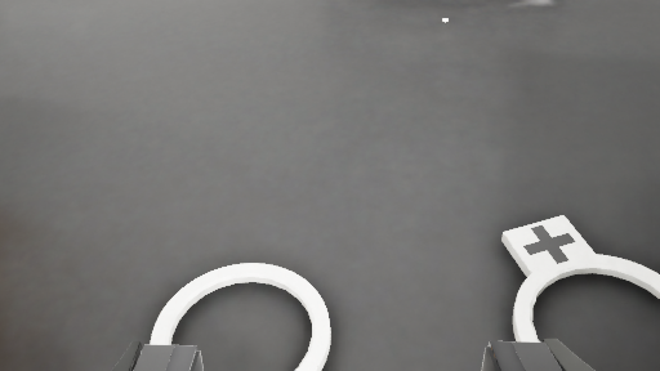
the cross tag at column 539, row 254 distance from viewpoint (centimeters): 24.4
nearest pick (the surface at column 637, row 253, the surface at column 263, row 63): surface at column 637, row 253
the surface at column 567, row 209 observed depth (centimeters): 26.7
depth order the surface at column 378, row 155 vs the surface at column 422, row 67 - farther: surface at column 422, row 67
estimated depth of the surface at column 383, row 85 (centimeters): 33.9
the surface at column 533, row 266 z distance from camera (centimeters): 24.0
